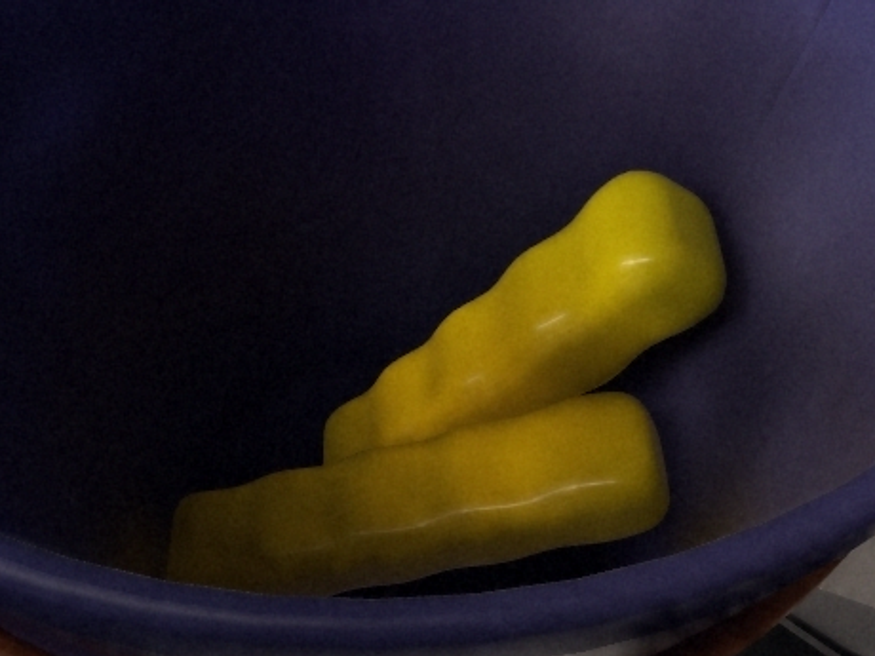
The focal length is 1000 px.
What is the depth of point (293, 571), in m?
0.101
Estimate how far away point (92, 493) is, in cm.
9.3
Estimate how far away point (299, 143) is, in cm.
10.4
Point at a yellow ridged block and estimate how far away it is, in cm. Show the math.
Pixel: (366, 516)
Edges: (169, 554), (663, 454)
Size in pixels = √((663 − 169)² + (554 − 454)²) = 504 px
True size ≈ 5.2 cm
Distance = focal length × true size ÷ size in pixels = 1000 × 5.2 ÷ 504 = 10.3 cm
